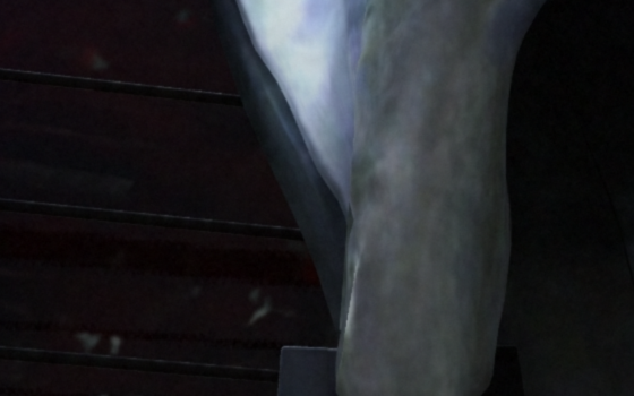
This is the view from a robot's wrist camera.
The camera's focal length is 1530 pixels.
<question>Compared with the spot at pixel column 71, row 235, is the spot at pixel column 511, row 104 farther from the camera?
(1) Yes
(2) No</question>
<answer>(2)</answer>
<question>Compared with the spot at pixel column 368, row 298, is the spot at pixel column 205, row 69 farther from the camera?
(1) No
(2) Yes</question>
<answer>(2)</answer>
<question>Compared with the spot at pixel column 277, row 46, is the spot at pixel column 183, row 129 farther from the camera?
(1) No
(2) Yes</question>
<answer>(2)</answer>
<question>So how far away from us is the spot at pixel column 136, row 200 in this picture?
(1) 82.1 cm
(2) 150.4 cm
(3) 44.8 cm
(4) 24.5 cm</question>
<answer>(3)</answer>
<question>Estimate the distance that separates the spot at pixel column 368, row 298 and the spot at pixel column 277, row 46.
(1) 10.6 cm
(2) 6.5 cm</question>
<answer>(2)</answer>
